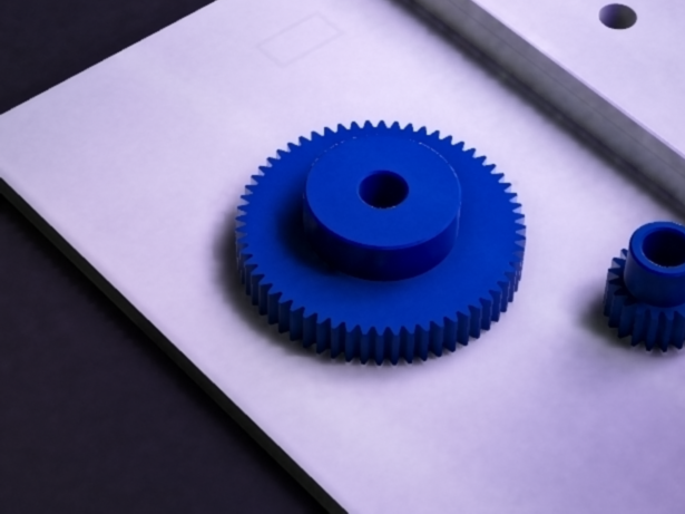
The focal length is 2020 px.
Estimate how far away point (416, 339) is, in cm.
41.9
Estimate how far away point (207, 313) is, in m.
0.428
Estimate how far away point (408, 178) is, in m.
0.430
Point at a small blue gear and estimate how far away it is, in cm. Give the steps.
Location: (659, 296)
Opposite edges: (646, 349), (673, 223)
Span in pixels = √((673 − 646)² + (349 − 223)²) = 129 px
Physical span ≈ 2.7 cm
Distance from the camera = focal length × physical span ÷ span in pixels = 2020 × 2.7 ÷ 129 = 42.3 cm
